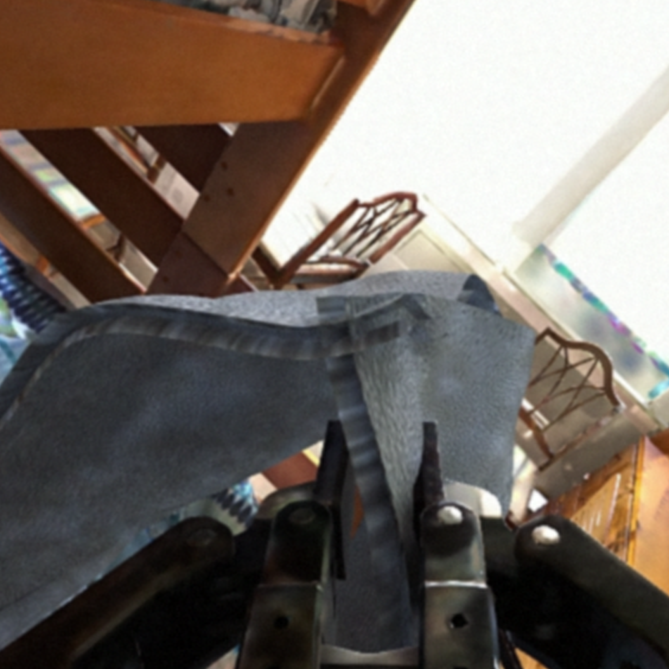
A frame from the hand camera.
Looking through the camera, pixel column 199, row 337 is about 0.137m away.
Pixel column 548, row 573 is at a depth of 0.108m.
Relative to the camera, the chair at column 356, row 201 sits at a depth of 2.107m.
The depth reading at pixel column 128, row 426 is 0.249m.
